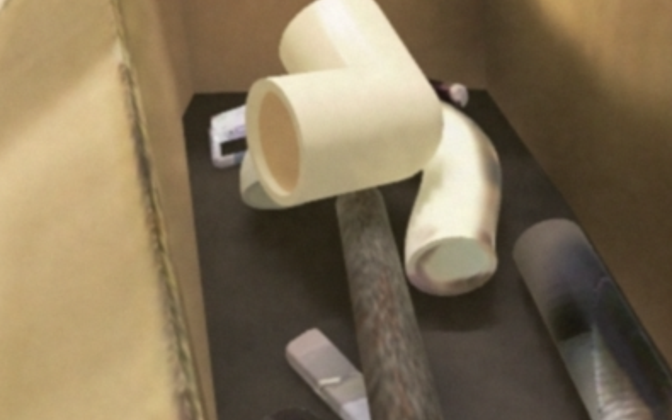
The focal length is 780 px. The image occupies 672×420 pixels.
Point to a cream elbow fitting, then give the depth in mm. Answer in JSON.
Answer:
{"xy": [305, 124], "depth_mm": 225}

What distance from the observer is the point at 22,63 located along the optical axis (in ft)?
0.38

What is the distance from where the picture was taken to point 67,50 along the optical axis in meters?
0.11

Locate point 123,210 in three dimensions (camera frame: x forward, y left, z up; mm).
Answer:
(84, 22, 0)

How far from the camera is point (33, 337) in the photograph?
0.08 m

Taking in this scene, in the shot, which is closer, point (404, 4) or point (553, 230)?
point (553, 230)

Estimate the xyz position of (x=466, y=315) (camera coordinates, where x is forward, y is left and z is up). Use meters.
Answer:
(0.246, -0.042, -0.034)

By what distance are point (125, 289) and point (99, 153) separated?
0.89 inches

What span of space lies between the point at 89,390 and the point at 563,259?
0.609 feet

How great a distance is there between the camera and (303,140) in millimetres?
225

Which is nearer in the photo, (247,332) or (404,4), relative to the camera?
(247,332)

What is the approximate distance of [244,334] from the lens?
23.9cm

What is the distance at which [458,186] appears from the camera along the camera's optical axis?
9.97 inches

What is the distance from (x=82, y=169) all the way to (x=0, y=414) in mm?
29

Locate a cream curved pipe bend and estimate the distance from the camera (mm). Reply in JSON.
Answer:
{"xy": [456, 225], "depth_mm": 236}

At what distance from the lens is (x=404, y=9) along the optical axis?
1.123 feet

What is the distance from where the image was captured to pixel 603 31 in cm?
23.4
